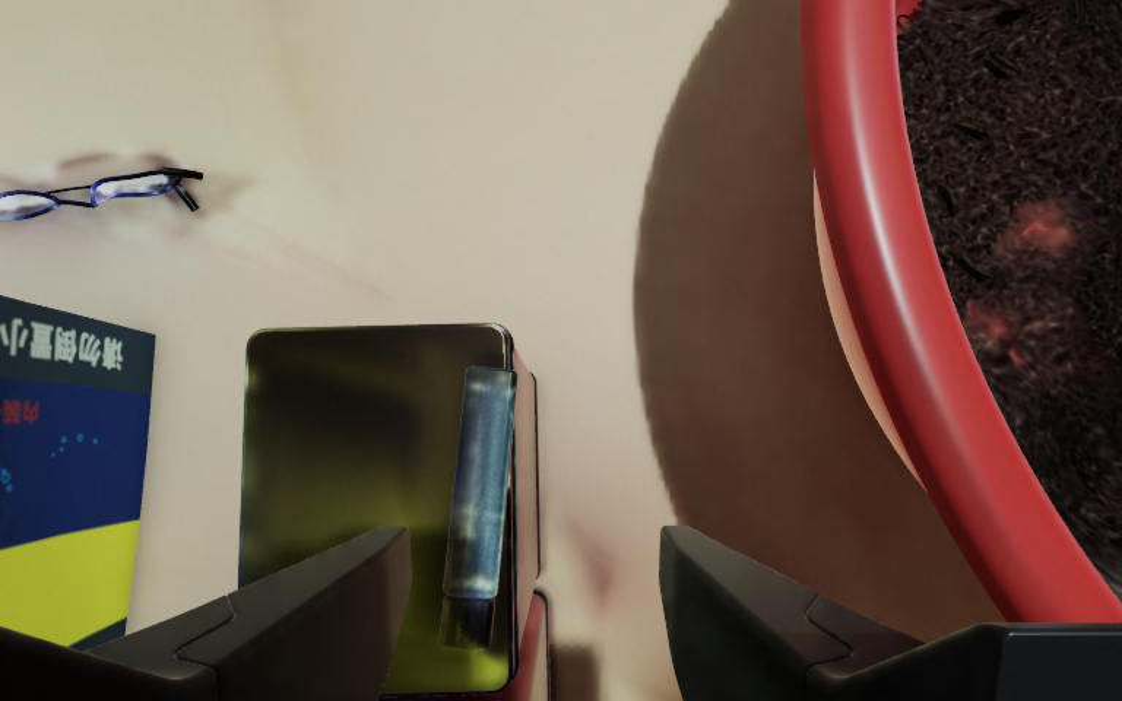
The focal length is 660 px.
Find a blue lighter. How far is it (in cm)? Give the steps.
Pixel: (479, 551)
Edge pixels: (464, 649), (492, 368)
Size in pixels = √((492 - 464)² + (649 - 368)²) = 282 px
True size ≈ 8.9 cm
Depth = focal length × true size / size in pixels = 660 × 8.9 / 282 = 20.8 cm
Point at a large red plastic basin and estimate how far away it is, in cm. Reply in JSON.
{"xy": [910, 346], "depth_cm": 19.2}
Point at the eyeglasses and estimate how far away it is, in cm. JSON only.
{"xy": [130, 187], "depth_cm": 41.1}
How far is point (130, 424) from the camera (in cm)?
39.4
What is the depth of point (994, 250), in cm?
40.6
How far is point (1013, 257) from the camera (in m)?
0.41
